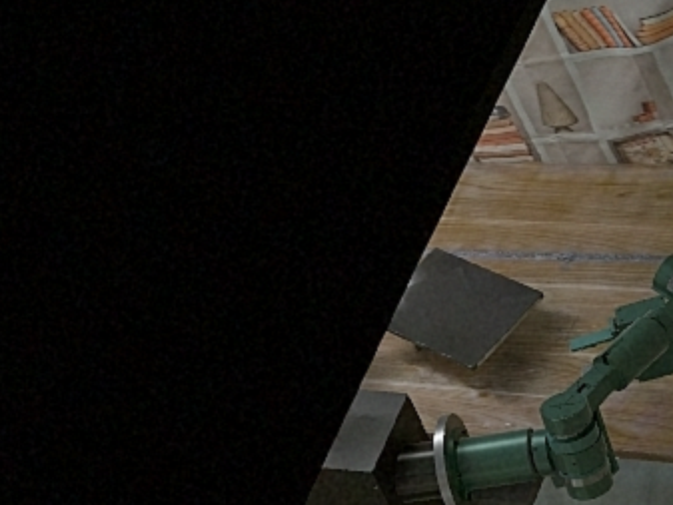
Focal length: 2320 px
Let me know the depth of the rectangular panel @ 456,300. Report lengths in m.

4.50 m

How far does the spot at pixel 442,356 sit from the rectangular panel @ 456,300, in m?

0.14 m

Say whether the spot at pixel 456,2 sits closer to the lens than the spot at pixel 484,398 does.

yes

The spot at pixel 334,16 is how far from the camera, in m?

2.71 m

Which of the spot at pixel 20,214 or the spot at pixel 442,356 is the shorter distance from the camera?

the spot at pixel 20,214

